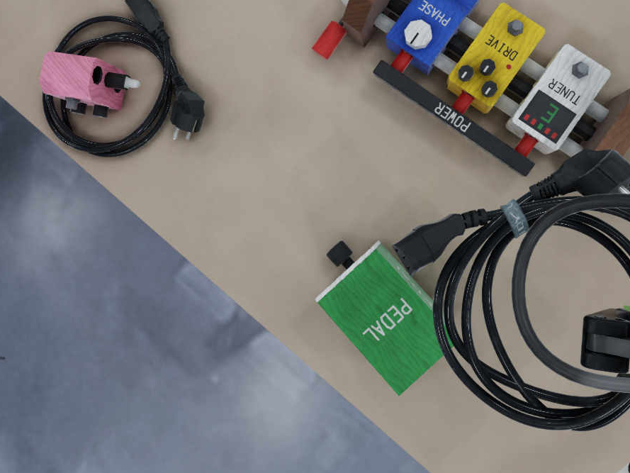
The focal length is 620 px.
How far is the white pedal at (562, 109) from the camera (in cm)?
60.8
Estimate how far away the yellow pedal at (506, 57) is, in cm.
61.4
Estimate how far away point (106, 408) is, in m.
1.555
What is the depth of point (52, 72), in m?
0.634
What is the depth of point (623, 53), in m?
0.659
